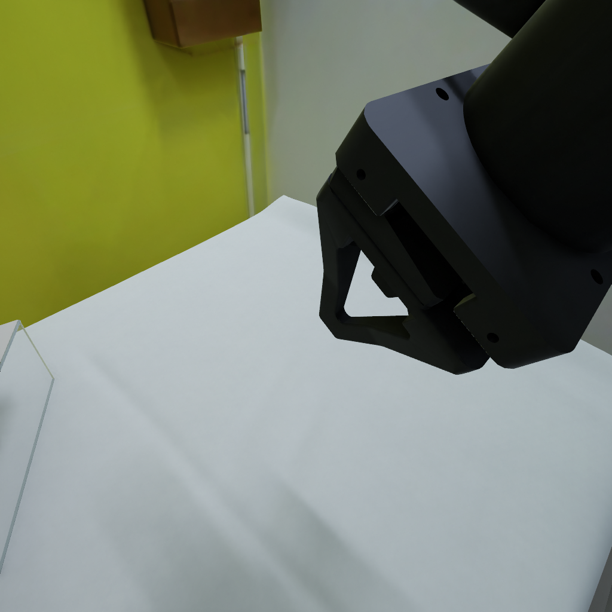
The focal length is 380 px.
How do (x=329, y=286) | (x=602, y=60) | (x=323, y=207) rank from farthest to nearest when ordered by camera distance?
(x=329, y=286) → (x=323, y=207) → (x=602, y=60)

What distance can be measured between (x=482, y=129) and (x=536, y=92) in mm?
13

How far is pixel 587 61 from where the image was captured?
2.66 inches

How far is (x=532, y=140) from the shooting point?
0.078 metres

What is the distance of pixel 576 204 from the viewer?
80 mm

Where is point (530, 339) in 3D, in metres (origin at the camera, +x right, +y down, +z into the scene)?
(0.044, 0.006, 0.075)

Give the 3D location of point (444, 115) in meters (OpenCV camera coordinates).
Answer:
(0.033, -0.045, 0.090)

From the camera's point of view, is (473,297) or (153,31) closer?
(473,297)

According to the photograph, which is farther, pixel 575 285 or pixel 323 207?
pixel 323 207

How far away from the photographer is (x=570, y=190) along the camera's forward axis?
3.08 inches

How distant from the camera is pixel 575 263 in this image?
0.288 ft

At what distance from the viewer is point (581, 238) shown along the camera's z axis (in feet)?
0.283

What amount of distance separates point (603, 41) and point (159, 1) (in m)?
1.024

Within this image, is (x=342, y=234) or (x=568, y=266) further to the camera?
(x=342, y=234)

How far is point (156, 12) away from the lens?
32.96 inches

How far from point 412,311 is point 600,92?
0.059 m

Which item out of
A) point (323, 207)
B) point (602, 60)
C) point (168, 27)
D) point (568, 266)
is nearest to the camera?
point (602, 60)

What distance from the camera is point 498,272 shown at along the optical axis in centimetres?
7.5

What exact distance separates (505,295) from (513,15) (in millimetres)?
66

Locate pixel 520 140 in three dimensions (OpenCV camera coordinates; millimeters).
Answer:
(45, -35, 80)

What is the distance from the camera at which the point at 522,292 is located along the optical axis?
0.076m
